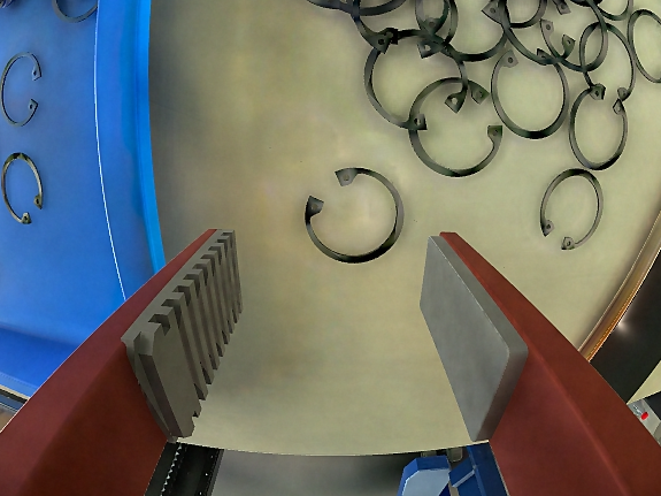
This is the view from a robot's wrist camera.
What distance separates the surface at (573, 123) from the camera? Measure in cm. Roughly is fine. 10 centimetres
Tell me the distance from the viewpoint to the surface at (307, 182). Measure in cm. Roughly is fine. 12 centimetres
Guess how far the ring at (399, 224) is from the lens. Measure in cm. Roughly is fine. 12 centimetres
